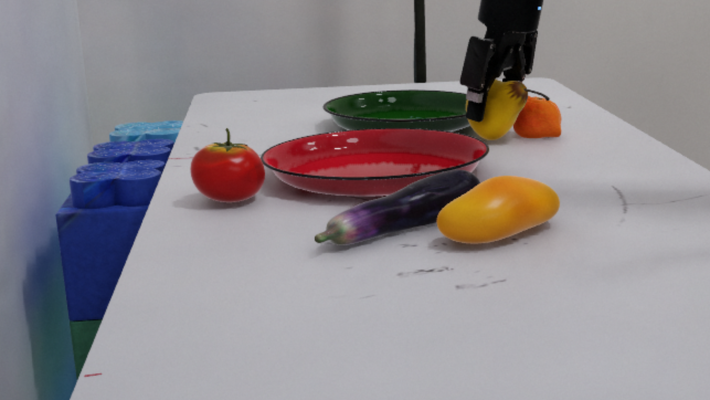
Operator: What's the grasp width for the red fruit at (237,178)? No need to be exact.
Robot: 7cm.
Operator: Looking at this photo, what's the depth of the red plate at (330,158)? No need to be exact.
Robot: 125cm.
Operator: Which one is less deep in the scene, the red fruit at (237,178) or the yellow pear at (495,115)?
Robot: The red fruit.
